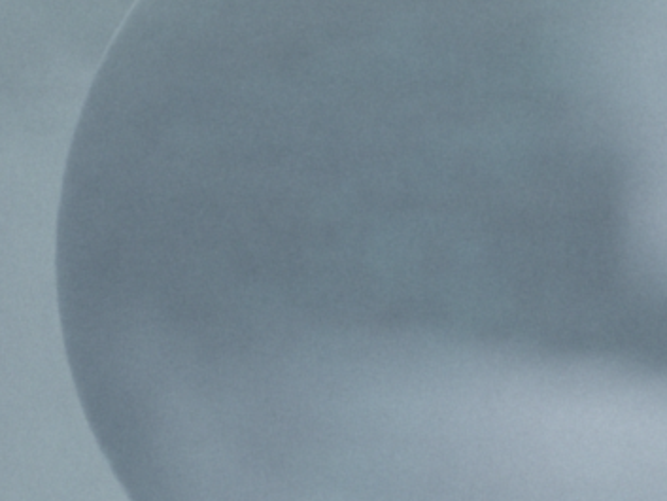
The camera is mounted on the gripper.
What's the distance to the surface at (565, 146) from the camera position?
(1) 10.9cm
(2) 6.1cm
2
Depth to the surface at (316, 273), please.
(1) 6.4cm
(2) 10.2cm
1
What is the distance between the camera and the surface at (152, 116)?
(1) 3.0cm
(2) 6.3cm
2
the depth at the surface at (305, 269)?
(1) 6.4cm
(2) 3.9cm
1
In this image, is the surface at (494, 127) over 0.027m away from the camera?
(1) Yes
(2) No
1
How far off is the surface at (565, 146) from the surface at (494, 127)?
0.5cm
